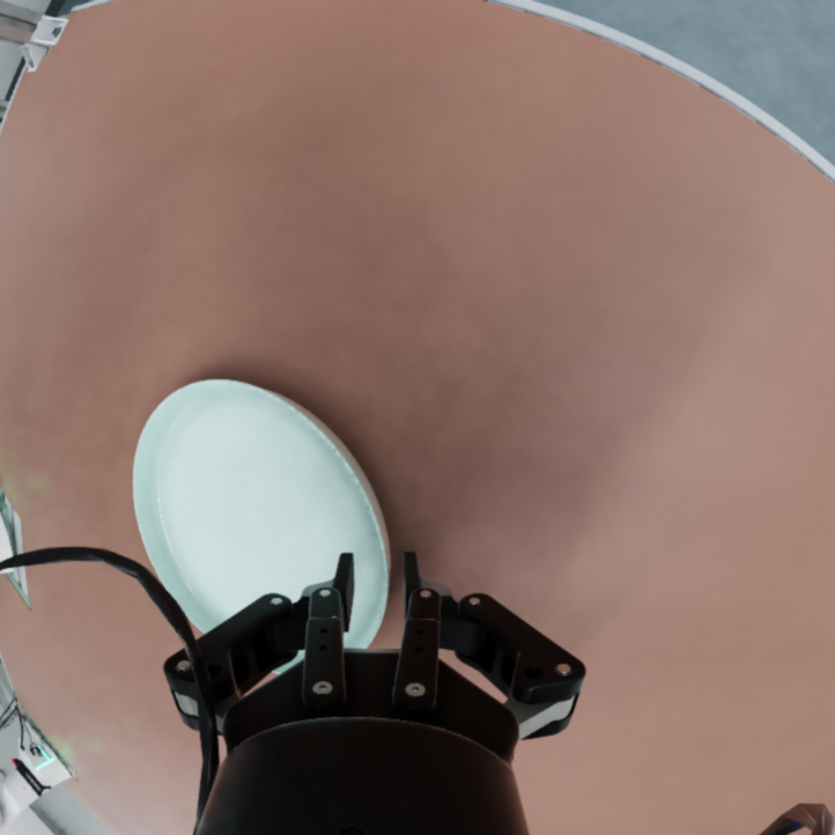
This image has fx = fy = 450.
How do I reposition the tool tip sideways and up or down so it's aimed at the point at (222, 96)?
9.5 cm to the left; 26.5 cm up
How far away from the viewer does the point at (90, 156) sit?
24.5 cm
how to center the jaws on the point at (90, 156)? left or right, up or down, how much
23.3 cm to the left; 27.4 cm up
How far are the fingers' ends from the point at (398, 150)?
19.9 cm
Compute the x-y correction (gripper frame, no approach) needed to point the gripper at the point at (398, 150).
0.9 cm to the right; 19.8 cm up
